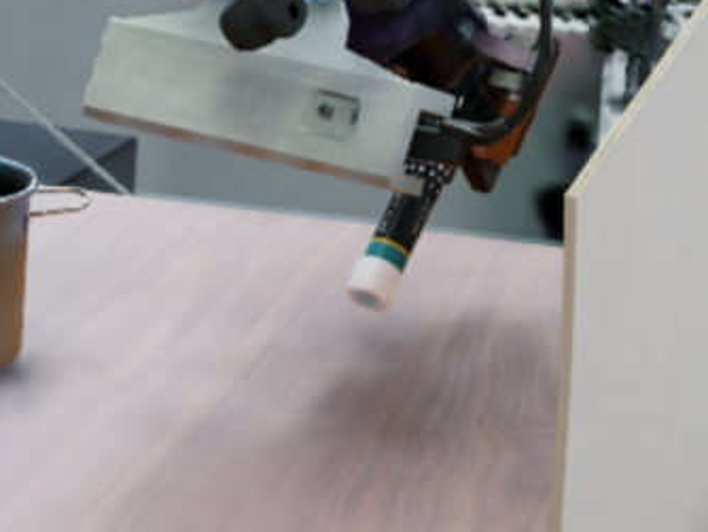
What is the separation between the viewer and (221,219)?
1.821 m

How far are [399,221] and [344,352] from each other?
5.8cm

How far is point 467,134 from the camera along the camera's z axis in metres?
1.487

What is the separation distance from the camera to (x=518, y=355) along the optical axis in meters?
1.642

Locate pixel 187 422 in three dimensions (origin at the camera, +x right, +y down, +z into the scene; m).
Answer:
(-0.060, 0.056, 1.522)

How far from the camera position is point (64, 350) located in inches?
63.08

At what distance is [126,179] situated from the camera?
128.02 inches

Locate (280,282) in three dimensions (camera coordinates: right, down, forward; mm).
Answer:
(-30, 7, 1723)

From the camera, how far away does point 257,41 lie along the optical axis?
1.453 meters

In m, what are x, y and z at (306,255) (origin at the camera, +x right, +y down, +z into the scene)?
(-0.020, -0.004, 1.771)

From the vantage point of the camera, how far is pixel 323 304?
5.564ft

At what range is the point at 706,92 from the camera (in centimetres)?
148.4

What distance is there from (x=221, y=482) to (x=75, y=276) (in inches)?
10.71

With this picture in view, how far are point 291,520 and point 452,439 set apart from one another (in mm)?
121

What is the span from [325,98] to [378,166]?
3.5cm

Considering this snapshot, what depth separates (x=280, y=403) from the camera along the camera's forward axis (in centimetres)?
155.4

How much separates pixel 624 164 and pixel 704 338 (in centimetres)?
29.6

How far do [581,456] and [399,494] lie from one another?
8.87 inches
